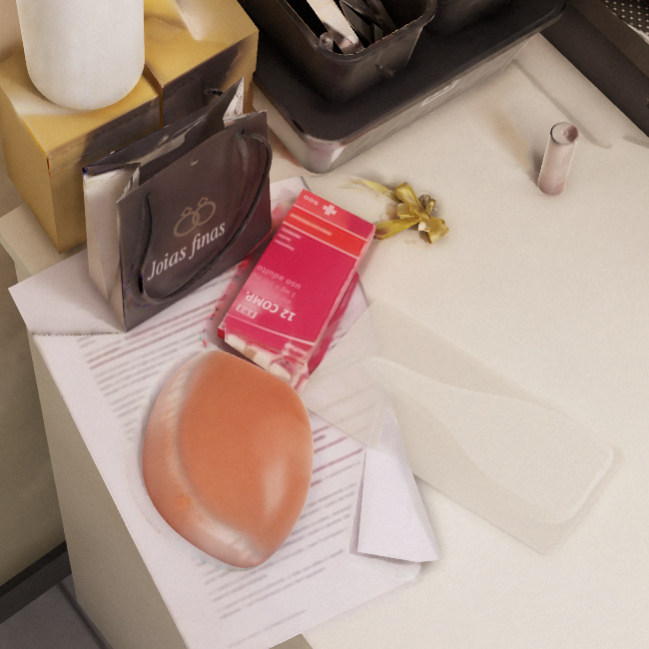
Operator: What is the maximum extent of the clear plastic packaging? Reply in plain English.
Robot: From one end to the other, the clear plastic packaging is roughly 7.6 inches.
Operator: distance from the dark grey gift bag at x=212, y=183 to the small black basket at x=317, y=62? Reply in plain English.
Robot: The Euclidean distance from the dark grey gift bag at x=212, y=183 to the small black basket at x=317, y=62 measures 4.1 inches.
